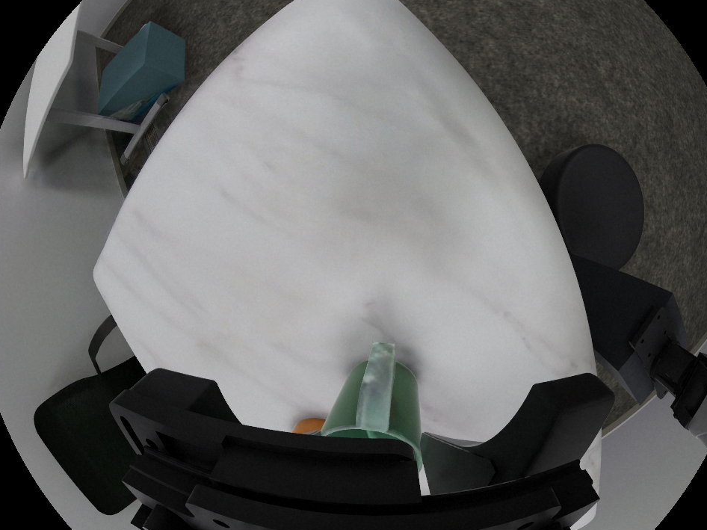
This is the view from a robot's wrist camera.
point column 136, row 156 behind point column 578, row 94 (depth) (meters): 0.479
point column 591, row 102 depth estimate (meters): 0.653
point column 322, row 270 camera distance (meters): 0.263
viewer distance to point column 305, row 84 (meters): 0.227
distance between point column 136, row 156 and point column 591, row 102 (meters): 2.329
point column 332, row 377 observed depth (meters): 0.288
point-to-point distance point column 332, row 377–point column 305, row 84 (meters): 0.318
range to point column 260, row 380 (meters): 0.313
